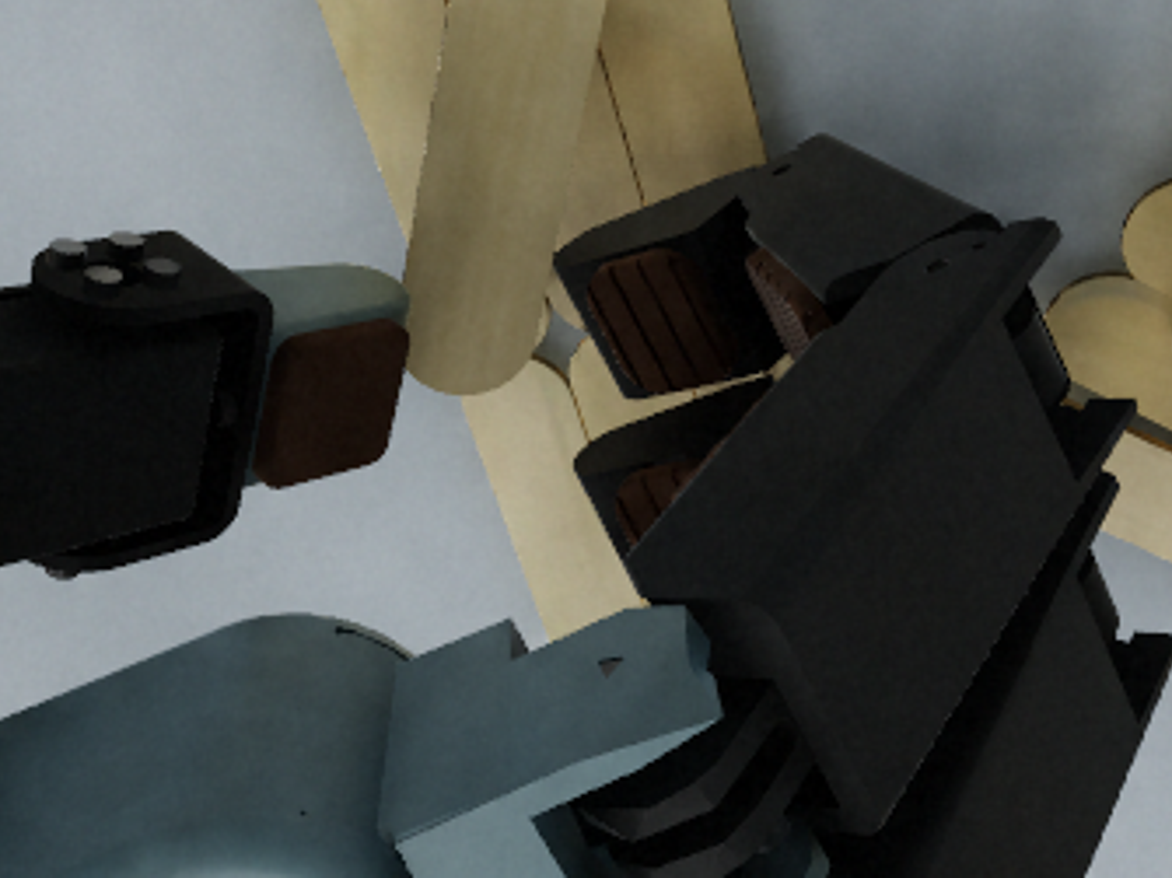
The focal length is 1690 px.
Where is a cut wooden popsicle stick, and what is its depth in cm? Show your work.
Position in the image: (505, 208)
Endpoints: (437, 64), (587, 95)
Apparent span = √((587 − 437)² + (95 − 64)²) = 153 px
Physical span ≈ 1.8 cm
Distance from the camera = focal length × physical span ÷ apparent span = 1690 × 1.8 ÷ 153 = 19.9 cm
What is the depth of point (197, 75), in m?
0.235
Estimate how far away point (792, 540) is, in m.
0.117
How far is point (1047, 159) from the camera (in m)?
0.211
